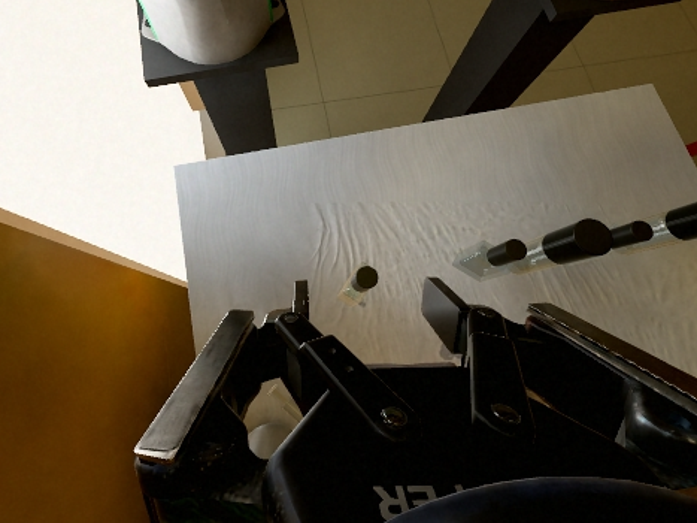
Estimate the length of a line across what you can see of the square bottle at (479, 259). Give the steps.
Real size ≈ 4.6 cm
Opposite edges: (462, 249), (504, 274)
Size in the image = √((504 − 462)² + (274 − 249)²) = 49 px
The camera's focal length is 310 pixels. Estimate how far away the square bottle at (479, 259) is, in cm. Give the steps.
Distance = focal length × real size / size in the image = 310 × 4.6 / 49 = 29.1 cm
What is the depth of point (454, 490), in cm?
6.0
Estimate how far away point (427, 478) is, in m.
0.062
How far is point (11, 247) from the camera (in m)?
0.210
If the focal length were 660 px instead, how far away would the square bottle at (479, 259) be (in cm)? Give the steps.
Distance = focal length × real size / size in the image = 660 × 4.6 / 49 = 62.0 cm
